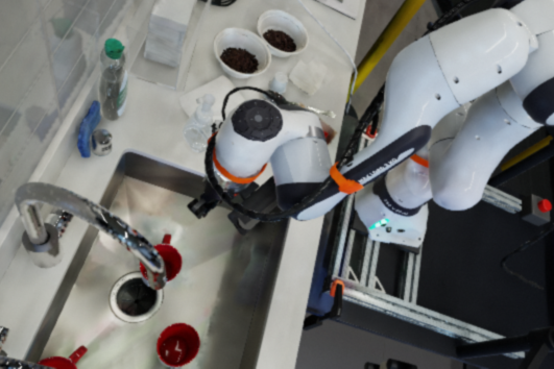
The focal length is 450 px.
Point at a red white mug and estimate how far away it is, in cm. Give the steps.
Position in the image: (177, 348)
Opposite edges: (156, 346), (199, 346)
Size in the image = 199 - 156 = 43 px
Actual size ~ 9.1 cm
Distance from the camera = focal length * actual size / size in the image = 450 * 9.1 / 43 = 95.2 cm
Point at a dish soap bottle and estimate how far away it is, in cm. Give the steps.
Position in the image: (107, 84)
Opposite edges: (98, 83), (128, 83)
Size in the image = 128 - 98 = 30 px
Actual size ~ 5.9 cm
Distance from the camera = focal length * actual size / size in the image = 450 * 5.9 / 30 = 88.5 cm
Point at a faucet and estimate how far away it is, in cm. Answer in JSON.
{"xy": [146, 253], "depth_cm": 61.2}
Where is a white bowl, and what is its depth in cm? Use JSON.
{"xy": [288, 26], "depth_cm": 133.4}
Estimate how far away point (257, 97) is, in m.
1.22
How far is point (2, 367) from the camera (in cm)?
59.1
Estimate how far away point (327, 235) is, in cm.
117.9
